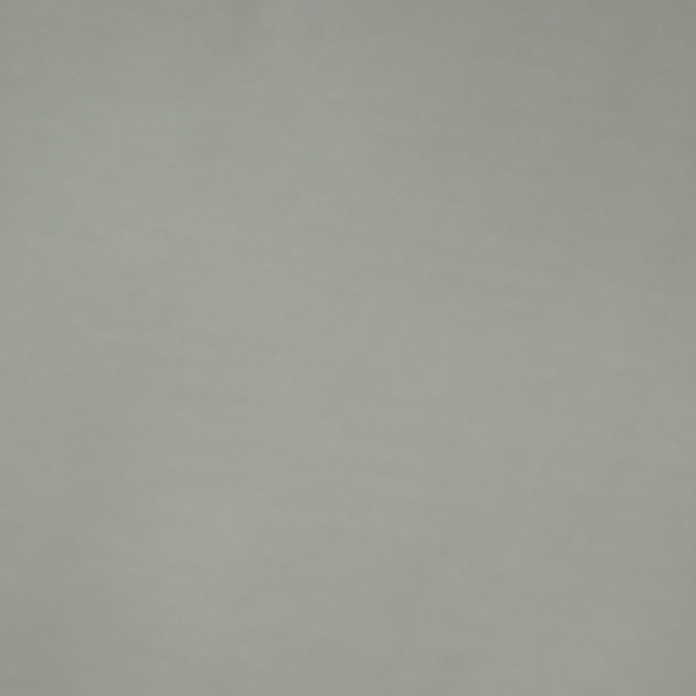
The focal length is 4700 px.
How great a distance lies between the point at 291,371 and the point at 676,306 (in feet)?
0.114

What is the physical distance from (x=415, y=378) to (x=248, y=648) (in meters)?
0.030

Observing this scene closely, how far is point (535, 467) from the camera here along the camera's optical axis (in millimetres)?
411

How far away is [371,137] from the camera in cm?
43.1

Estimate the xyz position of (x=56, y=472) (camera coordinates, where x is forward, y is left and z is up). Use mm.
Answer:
(417, 26, -11)

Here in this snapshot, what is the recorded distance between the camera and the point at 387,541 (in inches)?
16.09

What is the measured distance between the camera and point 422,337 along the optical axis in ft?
1.376

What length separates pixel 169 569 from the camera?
410mm

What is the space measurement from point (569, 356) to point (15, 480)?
5.0 cm

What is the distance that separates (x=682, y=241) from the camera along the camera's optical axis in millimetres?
421

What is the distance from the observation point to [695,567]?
0.404m

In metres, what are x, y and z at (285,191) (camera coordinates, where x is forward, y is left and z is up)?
(0.429, 0.006, 0.014)

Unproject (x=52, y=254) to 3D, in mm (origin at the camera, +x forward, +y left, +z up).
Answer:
(429, 27, 9)

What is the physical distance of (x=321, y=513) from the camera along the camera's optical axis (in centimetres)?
41.1

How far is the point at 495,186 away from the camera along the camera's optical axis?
16.81 inches
